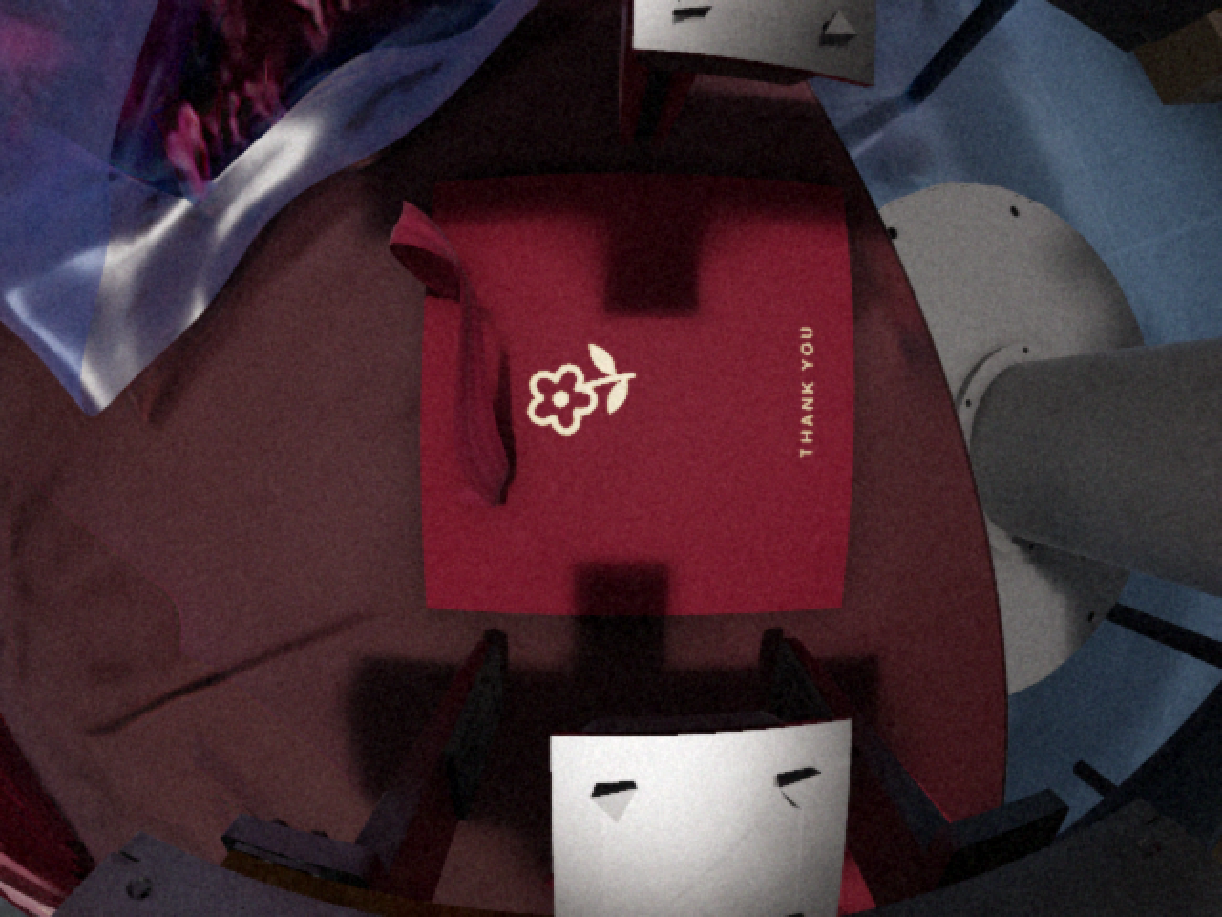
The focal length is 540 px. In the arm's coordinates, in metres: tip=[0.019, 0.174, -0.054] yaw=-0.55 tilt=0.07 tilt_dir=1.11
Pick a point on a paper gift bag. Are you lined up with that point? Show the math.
Paper gift bag: at (569, 381)
Where the gripper would land: (637, 658)
Offset right in the picture: about -0.021 m
Offset up in the picture: about 0.087 m
Picture right, in the arm's axes = (cos(yaw), sin(yaw)) = (cos(-0.55), sin(-0.55)) = (0.853, -0.523)
Picture up, in the arm's axes = (-sin(yaw), cos(yaw)) = (0.523, 0.853)
Move = offset right * picture right + offset up * picture up = -0.021 * (0.853, -0.523) + 0.087 * (0.523, 0.853) = (0.028, 0.085) m
Goal = tip + move = (0.019, 0.174) + (0.028, 0.085) = (0.047, 0.259) m
Distance to move = sqrt(0.028^2 + 0.085^2) = 0.089 m
Lined up (within 0.02 m)? 0.089 >= 0.02, so no
